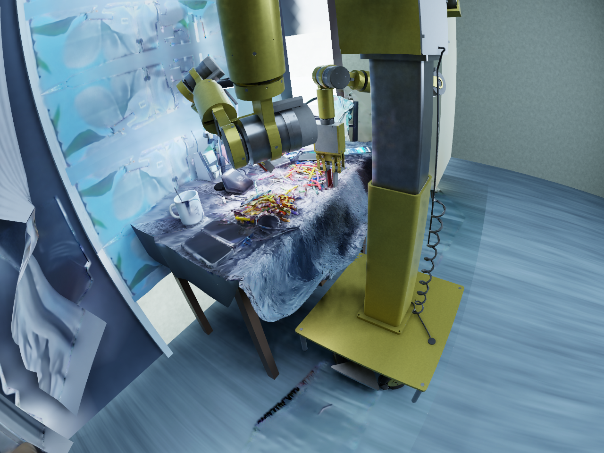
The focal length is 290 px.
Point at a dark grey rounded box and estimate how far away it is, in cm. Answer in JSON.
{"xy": [230, 178], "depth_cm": 97.8}
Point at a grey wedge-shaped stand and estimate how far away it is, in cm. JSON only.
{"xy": [208, 156], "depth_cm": 110.3}
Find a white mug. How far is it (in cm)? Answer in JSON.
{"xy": [190, 214], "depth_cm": 83.5}
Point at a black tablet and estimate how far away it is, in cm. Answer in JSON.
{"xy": [213, 249], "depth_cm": 72.4}
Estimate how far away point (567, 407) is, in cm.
69.5
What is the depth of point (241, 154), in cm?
42.2
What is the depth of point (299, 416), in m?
0.961
